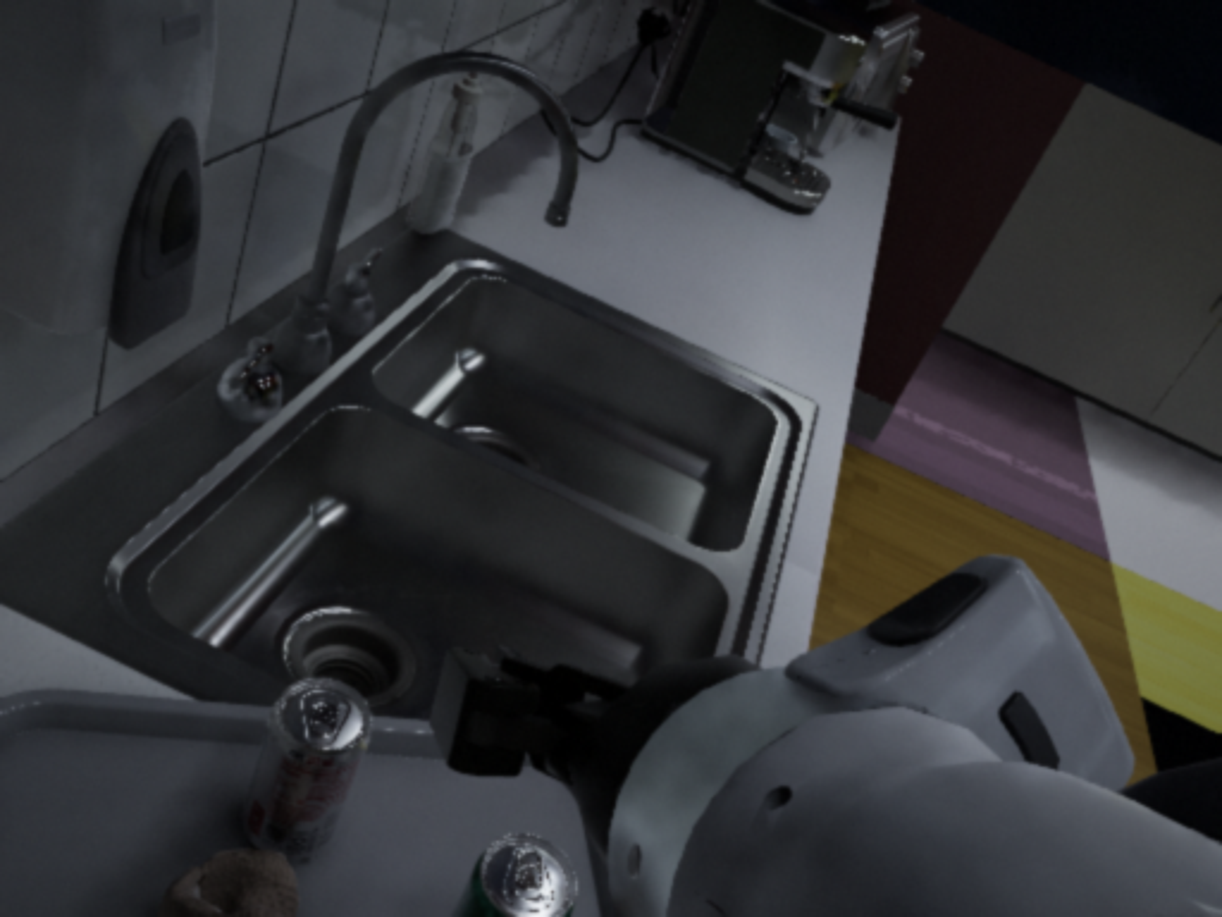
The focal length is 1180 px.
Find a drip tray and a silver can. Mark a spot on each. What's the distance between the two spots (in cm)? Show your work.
Drip tray: pixel (803, 180), depth ~ 208.8 cm
Silver can: pixel (313, 762), depth ~ 64.5 cm
Difference in the image plane ~ 83.1 cm
Depth difference = 208.8 - 64.5 = 144.3 cm
Total distance = sqrt(difference in the image plane**2 + depth difference**2) = sqrt(83.1**2 + 144.3**2) = 166.5 cm
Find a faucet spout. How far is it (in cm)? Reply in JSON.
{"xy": [516, 75], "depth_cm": 101.8}
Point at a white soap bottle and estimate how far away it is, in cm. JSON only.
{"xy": [449, 137], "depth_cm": 139.4}
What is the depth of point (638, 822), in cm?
25.9
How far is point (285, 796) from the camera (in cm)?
66.1
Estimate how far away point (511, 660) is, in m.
0.396
